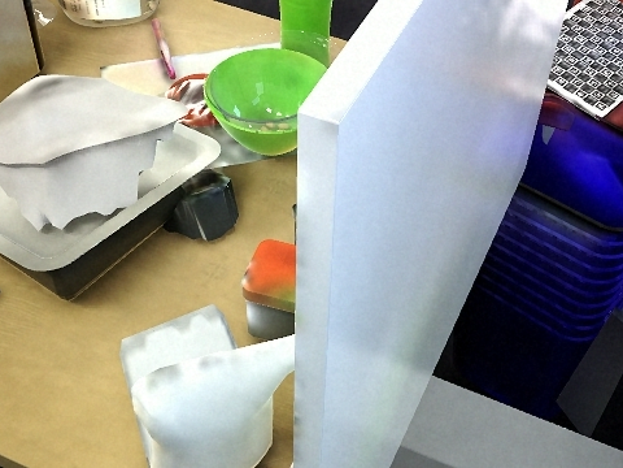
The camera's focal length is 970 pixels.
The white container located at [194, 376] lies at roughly eight hundred eleven millimetres from the camera.
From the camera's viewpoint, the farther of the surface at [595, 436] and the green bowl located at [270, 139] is the surface at [595, 436].
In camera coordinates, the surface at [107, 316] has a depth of one thousand thirty-four millimetres.
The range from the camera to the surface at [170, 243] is one thousand one hundred four millimetres.
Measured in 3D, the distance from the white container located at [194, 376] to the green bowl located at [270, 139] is three hundred ninety millimetres.
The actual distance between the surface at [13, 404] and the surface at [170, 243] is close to two hundred fifty millimetres.
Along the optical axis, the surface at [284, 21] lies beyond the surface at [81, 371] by two hundred fourteen millimetres.
